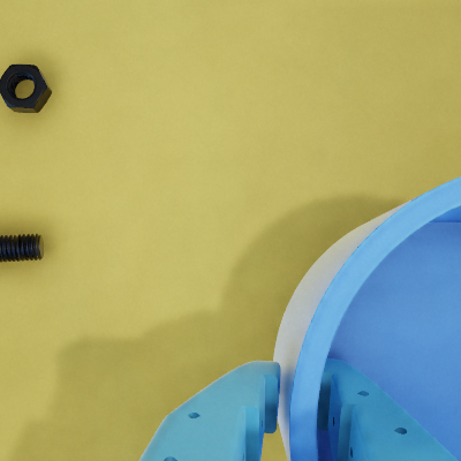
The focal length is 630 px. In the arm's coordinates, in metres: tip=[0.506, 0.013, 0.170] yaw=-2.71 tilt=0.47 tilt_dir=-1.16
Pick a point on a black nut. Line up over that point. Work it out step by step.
Black nut: at (37, 100)
Spot straight below the gripper: (228, 334)
Error right in the picture ≈ -0.057 m
Error up in the picture ≈ 0.070 m
Picture right, in the arm's axes = (cos(yaw), sin(yaw)) = (cos(-2.71), sin(-2.71)) = (-0.908, -0.418)
Picture up, in the arm's axes = (-sin(yaw), cos(yaw)) = (0.418, -0.908)
Move = error right × picture right + error up × picture up = -0.057 × (-0.908, -0.418) + 0.070 × (0.418, -0.908) = (0.081, -0.040) m
Goal = tip + move = (0.506, 0.013) + (0.081, -0.040) = (0.587, -0.027) m
Distance to move = √(0.081² + (-0.040)²) = 0.090 m
Lined up to begin with (within 0.02 m)? 0.090 ≥ 0.02, so no
